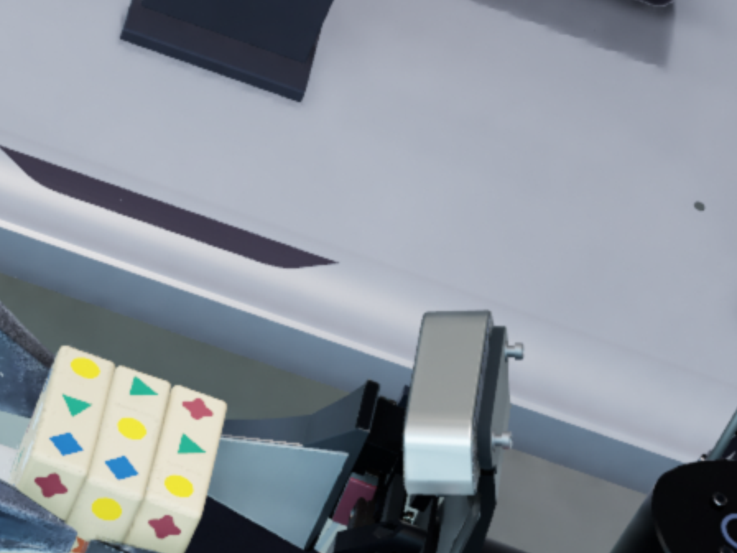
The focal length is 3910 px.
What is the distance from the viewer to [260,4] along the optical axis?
1.616 m

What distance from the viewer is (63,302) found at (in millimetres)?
1781

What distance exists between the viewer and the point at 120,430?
1.246 m

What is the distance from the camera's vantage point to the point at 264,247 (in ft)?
5.165

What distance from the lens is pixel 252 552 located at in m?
1.468
